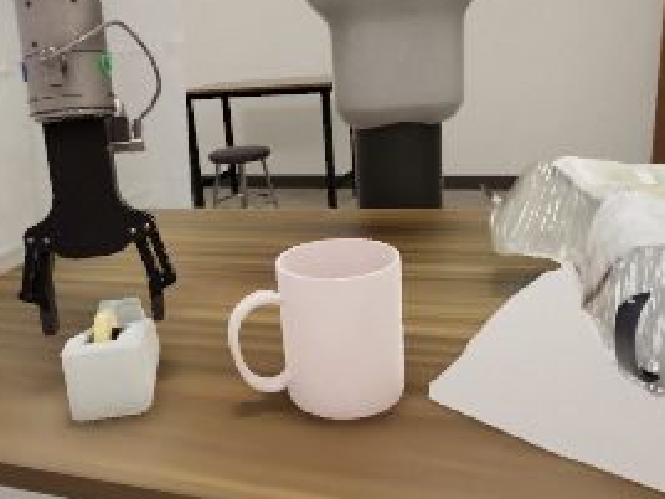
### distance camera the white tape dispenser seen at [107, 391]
0.422 m

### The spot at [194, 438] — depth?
0.405 m

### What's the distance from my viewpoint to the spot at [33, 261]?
0.442 m

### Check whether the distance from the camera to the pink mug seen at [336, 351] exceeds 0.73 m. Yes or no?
no

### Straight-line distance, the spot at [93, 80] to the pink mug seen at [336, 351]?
0.238 m

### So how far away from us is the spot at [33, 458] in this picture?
0.392 m

